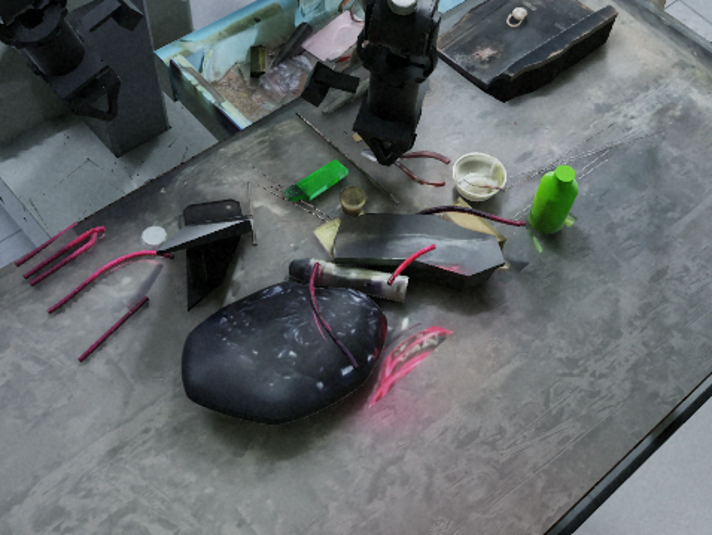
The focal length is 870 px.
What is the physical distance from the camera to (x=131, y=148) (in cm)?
166.6

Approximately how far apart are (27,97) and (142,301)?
810mm

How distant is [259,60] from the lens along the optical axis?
1.294m

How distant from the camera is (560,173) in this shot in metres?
0.994

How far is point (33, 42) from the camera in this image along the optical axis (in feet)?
3.172

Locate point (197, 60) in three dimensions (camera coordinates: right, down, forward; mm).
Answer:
(-222, -290, 1254)

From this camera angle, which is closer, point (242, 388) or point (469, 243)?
point (242, 388)

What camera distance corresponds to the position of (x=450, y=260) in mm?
985

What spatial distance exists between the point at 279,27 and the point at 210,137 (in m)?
0.421

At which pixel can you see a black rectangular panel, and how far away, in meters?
(212, 257), 1.011 meters

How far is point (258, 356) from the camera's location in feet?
2.966

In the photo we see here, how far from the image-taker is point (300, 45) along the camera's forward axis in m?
1.319

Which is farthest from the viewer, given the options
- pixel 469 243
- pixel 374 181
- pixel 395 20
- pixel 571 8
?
pixel 571 8

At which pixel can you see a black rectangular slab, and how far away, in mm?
(513, 61), 1192 mm

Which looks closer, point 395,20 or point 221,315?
point 395,20

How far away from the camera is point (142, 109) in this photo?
1.613m

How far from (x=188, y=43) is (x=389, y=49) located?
404 millimetres

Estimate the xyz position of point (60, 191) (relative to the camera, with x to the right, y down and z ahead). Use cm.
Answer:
(-53.2, -13.6, 160.7)

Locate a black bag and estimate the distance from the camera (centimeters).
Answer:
(270, 356), 90.6 centimeters

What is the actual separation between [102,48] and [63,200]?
29.9cm
